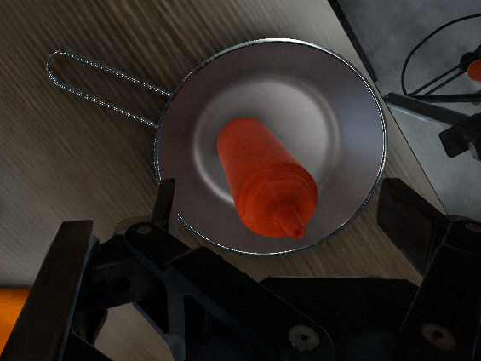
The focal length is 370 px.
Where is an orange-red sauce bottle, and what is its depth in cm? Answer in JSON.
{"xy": [264, 209], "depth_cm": 14.9}
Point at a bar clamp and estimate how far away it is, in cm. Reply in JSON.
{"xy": [476, 133], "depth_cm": 25.9}
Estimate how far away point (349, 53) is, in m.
0.224
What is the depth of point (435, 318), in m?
0.075
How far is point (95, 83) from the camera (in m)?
0.230
